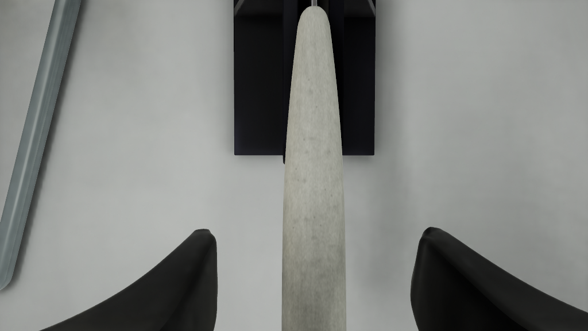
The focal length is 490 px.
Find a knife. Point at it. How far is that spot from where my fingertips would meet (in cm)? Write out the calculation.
Where the fingertips would meet: at (321, 266), depth ≈ 12.9 cm
Knife: at (314, 158), depth ≈ 13.7 cm
Forward = object depth − fingertip depth = 13.7 − 12.9 = 0.8 cm
Right of the fingertips ≈ -0.2 cm
Down from the fingertips ≈ -2.8 cm
Distance = √(forward² + right² + down²) = √(0.8² + (-0.2)² + (-2.8)²) = 2.9 cm
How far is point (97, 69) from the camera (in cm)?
28.1
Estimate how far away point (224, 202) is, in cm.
28.4
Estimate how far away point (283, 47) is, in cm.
15.7
